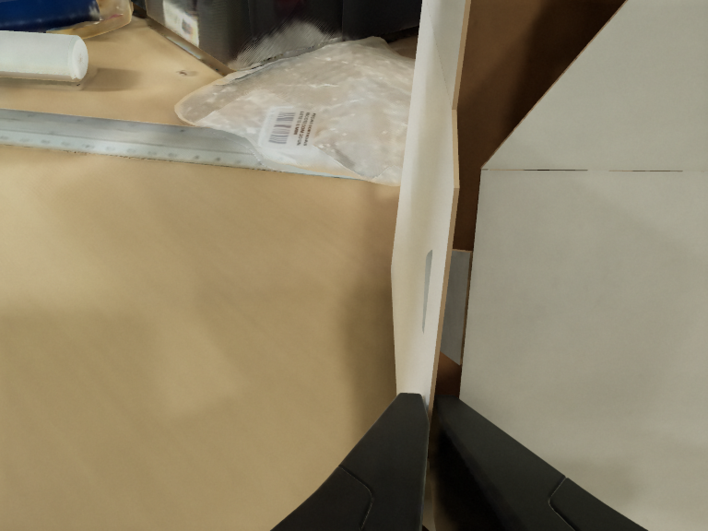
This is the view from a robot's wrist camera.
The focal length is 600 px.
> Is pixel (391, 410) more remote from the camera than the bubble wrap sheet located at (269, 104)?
No.
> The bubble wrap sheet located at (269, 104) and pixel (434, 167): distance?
About 0.226 m apart.
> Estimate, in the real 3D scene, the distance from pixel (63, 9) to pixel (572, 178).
About 0.396 m, straight-line.
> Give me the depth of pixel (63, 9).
Approximately 0.382 m.
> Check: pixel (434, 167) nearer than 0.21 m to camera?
Yes.
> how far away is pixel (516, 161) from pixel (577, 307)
Best guess: 0.029 m.
